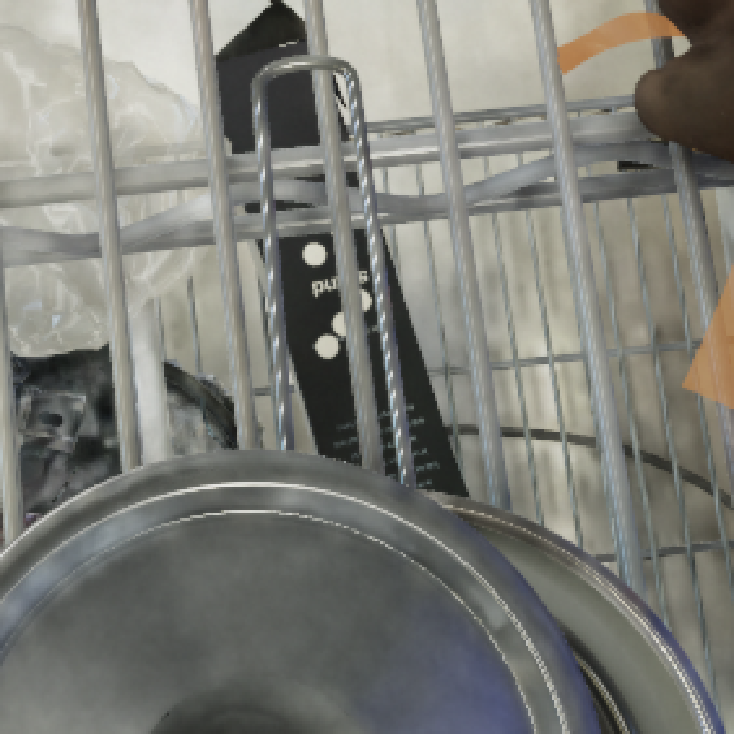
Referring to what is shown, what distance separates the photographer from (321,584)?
21.3cm

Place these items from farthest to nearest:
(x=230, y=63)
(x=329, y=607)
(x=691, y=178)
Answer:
(x=230, y=63) > (x=691, y=178) > (x=329, y=607)

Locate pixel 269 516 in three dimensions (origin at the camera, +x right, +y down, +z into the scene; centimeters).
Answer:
(-1.4, 2.1, 21.5)

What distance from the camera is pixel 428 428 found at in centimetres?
73.6

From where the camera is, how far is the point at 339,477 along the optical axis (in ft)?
0.704

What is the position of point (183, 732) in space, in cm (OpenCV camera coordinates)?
(-2.5, 5.0, 20.3)

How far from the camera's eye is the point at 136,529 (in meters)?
0.211

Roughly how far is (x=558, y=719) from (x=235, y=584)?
4.9 centimetres

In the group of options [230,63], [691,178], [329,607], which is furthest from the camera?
[230,63]

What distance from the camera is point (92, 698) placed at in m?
0.203

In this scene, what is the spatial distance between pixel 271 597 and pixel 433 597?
23 mm

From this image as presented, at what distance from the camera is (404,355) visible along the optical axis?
2.444 feet

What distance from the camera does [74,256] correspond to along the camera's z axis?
0.932 ft

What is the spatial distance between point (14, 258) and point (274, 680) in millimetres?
113

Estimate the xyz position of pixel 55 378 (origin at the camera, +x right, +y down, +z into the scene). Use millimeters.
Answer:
(-169, 6, 818)

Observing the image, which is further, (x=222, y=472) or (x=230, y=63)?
(x=230, y=63)

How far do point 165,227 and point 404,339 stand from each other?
1.554ft

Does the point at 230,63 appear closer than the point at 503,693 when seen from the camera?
No

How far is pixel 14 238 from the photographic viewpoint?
27.3 cm

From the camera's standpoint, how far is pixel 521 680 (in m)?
0.215

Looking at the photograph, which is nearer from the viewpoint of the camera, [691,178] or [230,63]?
[691,178]

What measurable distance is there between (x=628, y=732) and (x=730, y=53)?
111 mm

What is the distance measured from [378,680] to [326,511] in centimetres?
2.5
